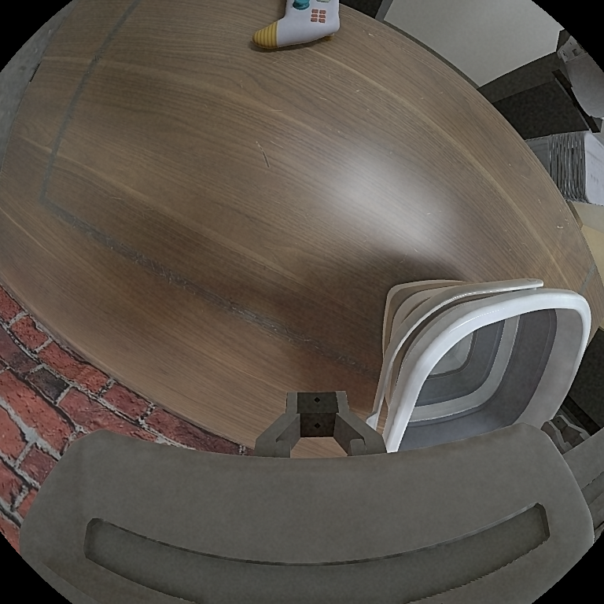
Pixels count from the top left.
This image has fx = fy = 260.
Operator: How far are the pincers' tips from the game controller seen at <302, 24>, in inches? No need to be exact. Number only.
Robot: 15
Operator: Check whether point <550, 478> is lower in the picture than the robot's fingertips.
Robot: yes
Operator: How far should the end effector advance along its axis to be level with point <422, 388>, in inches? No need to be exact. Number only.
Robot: 7
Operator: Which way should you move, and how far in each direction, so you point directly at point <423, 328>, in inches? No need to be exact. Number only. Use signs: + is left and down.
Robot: -3, 0
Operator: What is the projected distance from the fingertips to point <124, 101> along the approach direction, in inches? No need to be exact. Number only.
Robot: 9
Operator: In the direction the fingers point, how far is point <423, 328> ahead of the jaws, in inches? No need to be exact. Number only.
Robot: 3
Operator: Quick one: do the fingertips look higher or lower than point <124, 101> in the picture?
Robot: lower
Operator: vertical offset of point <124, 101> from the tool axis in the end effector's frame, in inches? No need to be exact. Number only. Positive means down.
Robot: -11
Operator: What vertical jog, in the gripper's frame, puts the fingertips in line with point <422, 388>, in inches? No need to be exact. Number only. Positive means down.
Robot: 6
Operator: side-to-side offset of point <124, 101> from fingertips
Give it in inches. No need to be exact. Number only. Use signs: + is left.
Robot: 10
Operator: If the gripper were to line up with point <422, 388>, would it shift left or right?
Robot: right
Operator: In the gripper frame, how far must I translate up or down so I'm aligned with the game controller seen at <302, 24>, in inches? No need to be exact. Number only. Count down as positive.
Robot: -13
